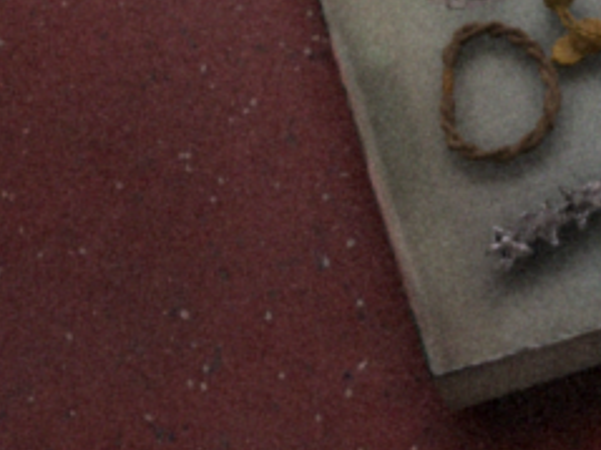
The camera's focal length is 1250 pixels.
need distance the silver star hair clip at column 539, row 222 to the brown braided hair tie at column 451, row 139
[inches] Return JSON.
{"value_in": 2.2}
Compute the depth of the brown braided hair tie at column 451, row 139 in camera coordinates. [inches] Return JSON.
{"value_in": 19.0}
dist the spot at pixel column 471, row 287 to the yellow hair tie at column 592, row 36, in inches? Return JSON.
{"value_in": 4.3}
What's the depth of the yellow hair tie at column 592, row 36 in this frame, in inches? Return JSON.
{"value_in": 18.7}
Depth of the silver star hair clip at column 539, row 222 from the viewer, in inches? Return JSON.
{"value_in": 17.6}
